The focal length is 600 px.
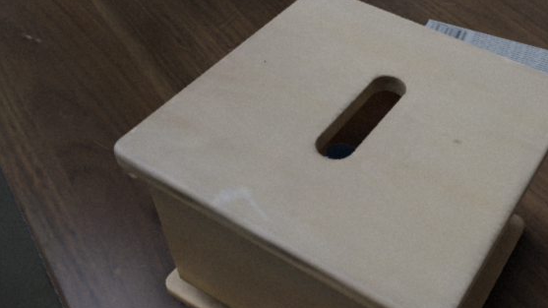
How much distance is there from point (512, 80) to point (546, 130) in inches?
1.34

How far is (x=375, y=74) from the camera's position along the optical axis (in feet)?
0.91

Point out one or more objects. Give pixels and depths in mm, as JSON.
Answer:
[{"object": "wooden box", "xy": [360, 256], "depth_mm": 209}]

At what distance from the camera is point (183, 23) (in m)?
0.50

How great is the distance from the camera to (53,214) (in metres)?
0.38

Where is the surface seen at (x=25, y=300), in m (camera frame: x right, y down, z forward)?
(-0.518, 0.311, 1.345)

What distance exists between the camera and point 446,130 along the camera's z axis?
0.817ft

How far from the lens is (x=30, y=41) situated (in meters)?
0.49

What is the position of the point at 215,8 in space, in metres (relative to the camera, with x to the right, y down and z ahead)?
(-0.046, -0.120, 0.517)

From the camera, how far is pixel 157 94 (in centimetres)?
44.5

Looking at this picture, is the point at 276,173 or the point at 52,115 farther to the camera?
the point at 52,115

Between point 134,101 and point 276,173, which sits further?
point 134,101

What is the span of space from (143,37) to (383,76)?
0.882ft

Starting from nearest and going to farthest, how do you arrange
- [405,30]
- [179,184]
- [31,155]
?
[179,184], [405,30], [31,155]

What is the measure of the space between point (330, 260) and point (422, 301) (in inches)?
1.38

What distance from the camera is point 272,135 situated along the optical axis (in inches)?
9.95

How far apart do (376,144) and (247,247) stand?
0.224 feet

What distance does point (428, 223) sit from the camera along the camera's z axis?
0.22 m
